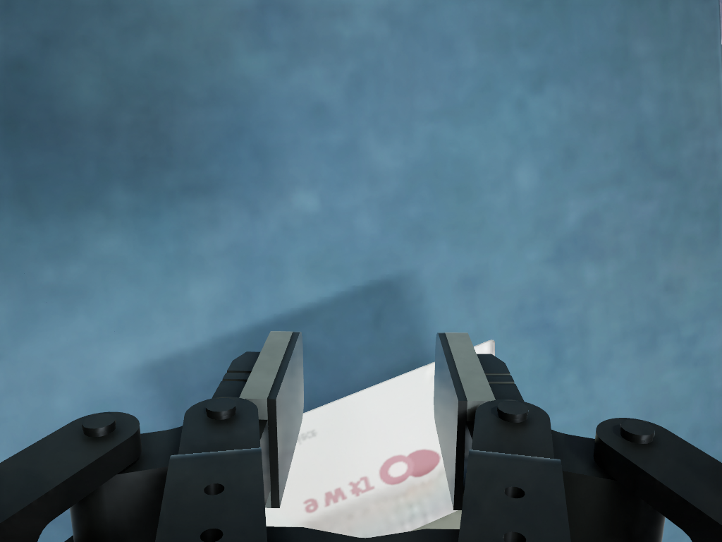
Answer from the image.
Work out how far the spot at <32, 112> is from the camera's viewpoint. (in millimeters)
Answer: approximately 229 millimeters
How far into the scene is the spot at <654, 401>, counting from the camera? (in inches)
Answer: approximately 11.7 inches
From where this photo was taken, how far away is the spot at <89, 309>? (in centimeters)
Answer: approximately 24.0 centimeters
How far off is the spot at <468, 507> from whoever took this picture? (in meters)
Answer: approximately 0.082 meters
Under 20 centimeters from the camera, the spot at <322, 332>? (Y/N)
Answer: N
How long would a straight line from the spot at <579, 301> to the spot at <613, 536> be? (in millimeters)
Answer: approximately 186 millimeters
